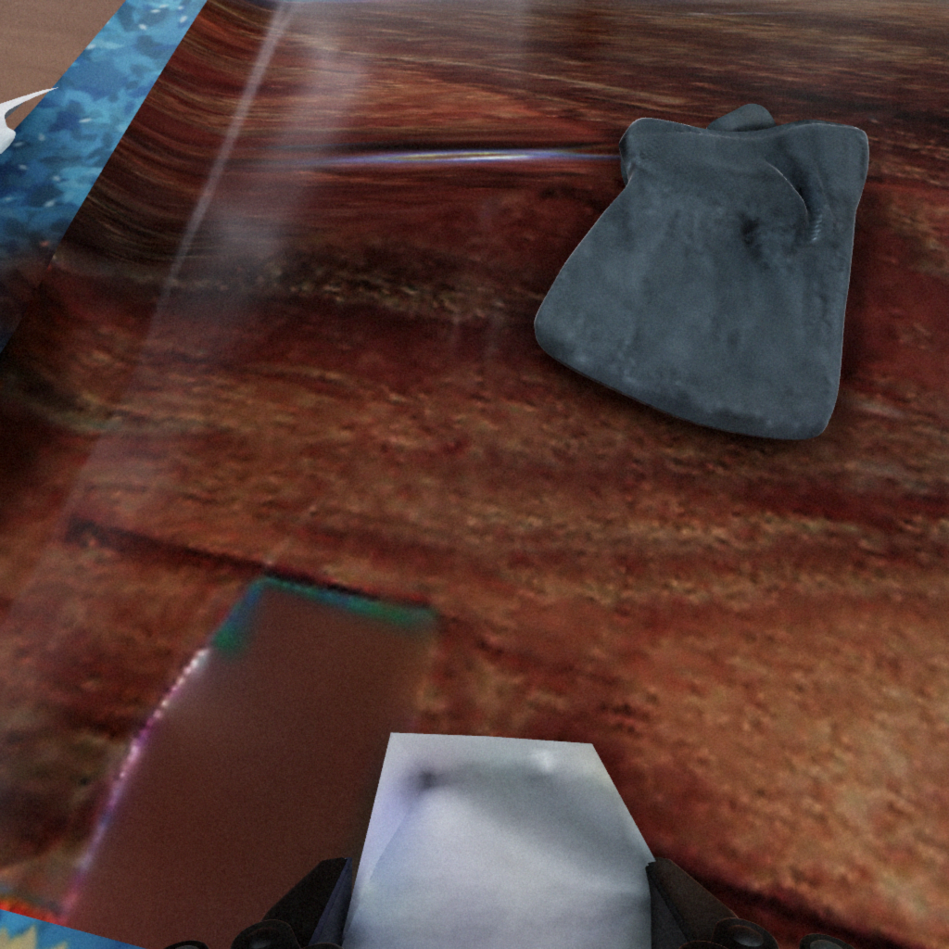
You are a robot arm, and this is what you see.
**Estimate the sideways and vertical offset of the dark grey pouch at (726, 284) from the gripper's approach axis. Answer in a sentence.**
Aligning the claw with the dark grey pouch at (726, 284) in the end effector's frame takes 10.2 cm to the right and 19.5 cm up.

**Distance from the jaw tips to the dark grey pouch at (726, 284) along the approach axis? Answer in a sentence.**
The approach-axis offset between the TCP and the dark grey pouch at (726, 284) is 7.8 cm.

